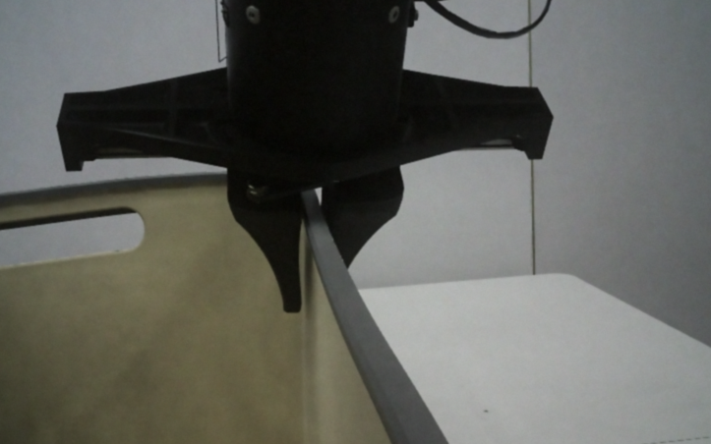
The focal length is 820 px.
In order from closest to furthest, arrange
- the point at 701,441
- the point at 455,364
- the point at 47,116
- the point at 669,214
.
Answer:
the point at 701,441 < the point at 455,364 < the point at 47,116 < the point at 669,214

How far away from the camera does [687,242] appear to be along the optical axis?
134.8 centimetres

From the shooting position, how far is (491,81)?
3.996 feet

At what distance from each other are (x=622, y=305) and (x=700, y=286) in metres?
0.40

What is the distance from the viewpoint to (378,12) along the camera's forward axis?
0.23 m

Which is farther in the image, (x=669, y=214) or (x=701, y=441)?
(x=669, y=214)

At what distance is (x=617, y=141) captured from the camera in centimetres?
128.2

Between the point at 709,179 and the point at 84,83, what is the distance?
99.2 cm

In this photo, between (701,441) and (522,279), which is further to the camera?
(522,279)

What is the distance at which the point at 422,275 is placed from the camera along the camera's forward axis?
1247mm

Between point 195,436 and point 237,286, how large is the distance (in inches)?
3.16

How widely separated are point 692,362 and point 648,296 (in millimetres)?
539

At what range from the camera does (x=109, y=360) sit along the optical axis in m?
0.40

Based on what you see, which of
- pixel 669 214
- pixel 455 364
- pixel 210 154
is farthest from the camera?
pixel 669 214

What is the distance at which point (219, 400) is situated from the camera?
0.41m

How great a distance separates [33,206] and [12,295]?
44 mm

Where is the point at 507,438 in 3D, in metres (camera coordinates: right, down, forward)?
(0.124, 0.177, 0.665)

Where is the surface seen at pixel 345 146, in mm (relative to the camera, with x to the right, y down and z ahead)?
(-3, -24, 257)

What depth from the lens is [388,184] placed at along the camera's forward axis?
0.924ft

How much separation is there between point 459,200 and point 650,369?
1.594ft

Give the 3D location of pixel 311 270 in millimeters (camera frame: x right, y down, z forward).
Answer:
(-16, 17, 291)

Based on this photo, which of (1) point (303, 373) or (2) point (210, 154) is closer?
(2) point (210, 154)

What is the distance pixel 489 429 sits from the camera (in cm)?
68.5
